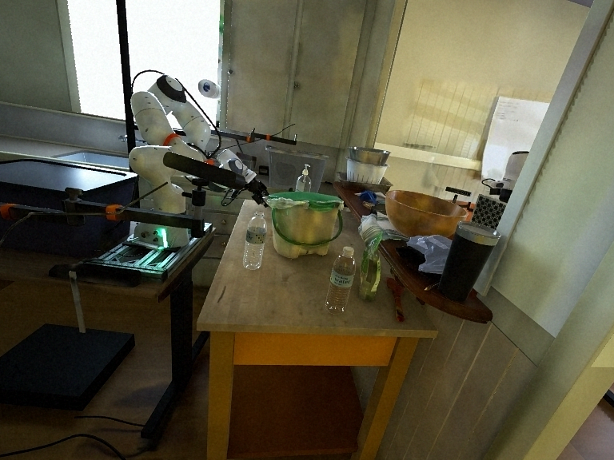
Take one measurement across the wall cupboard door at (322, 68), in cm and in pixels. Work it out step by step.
Physical size ≈ 38.3 cm
Edge pixels: (296, 64), (352, 74)
Apparent size = sqrt((352 - 296)^2 + (74 - 64)^2) = 57 px
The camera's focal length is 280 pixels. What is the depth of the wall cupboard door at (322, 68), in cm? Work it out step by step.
Depth = focal length * physical size / apparent size = 280 * 38.3 / 57 = 188.1 cm
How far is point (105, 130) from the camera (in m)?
2.137
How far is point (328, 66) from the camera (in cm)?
189.8
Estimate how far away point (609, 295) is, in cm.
43.3
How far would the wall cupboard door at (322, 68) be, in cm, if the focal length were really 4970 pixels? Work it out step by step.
Depth = focal length * physical size / apparent size = 4970 * 38.3 / 57 = 3339.5 cm
